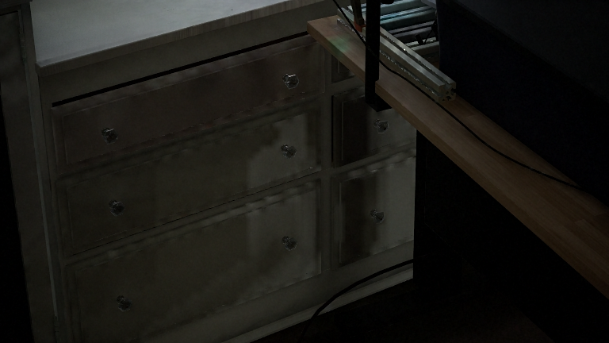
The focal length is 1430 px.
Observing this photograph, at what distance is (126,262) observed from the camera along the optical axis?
3136 mm

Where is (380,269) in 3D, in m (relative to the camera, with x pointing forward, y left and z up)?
(3.616, -0.192, -0.248)

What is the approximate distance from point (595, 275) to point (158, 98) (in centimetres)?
111.5

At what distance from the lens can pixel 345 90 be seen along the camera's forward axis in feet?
10.796

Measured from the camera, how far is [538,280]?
268.8 centimetres

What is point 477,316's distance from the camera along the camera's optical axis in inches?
138.96

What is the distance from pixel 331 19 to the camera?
10.076 feet

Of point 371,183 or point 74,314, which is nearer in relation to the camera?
point 74,314

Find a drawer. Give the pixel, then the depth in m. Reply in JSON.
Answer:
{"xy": [262, 258], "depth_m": 3.359}

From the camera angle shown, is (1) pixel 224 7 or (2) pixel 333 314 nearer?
(1) pixel 224 7

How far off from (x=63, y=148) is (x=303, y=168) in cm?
63.4

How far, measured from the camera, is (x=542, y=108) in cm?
248.1

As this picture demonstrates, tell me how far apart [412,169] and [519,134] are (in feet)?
3.082

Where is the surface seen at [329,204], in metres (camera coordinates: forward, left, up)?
(3.419, -0.060, -0.079)

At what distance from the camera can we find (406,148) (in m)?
3.481

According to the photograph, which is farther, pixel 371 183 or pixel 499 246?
pixel 371 183

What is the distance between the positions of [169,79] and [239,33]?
7.56 inches

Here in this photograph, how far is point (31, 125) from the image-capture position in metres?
2.870
